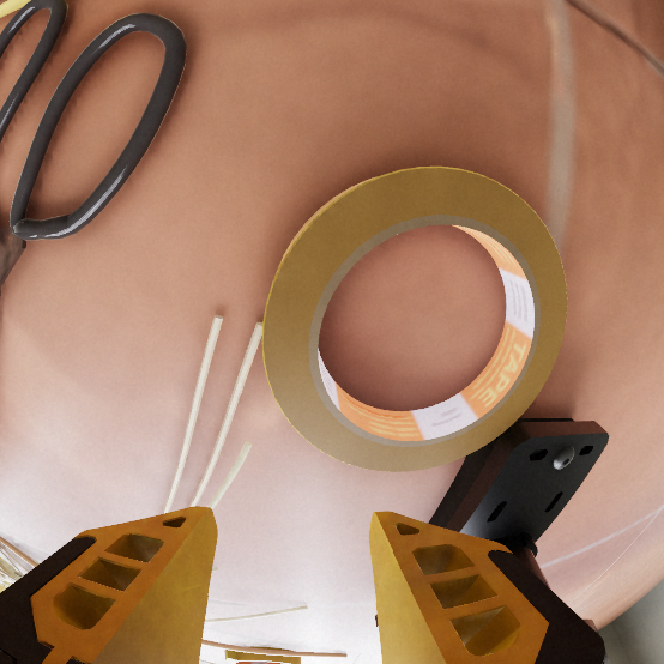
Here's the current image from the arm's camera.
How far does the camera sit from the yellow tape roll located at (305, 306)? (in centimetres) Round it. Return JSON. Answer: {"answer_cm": 9}
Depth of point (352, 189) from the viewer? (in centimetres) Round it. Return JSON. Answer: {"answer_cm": 8}
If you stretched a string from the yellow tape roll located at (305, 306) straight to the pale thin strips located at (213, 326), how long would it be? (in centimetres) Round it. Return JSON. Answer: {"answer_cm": 4}
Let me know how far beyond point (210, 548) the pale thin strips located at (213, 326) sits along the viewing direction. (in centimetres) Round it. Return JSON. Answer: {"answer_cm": 3}
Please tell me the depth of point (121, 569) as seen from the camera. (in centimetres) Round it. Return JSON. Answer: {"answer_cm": 5}
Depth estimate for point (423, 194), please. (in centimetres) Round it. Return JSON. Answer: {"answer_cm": 8}
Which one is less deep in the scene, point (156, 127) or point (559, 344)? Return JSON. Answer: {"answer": "point (156, 127)"}
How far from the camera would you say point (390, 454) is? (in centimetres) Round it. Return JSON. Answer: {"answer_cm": 12}
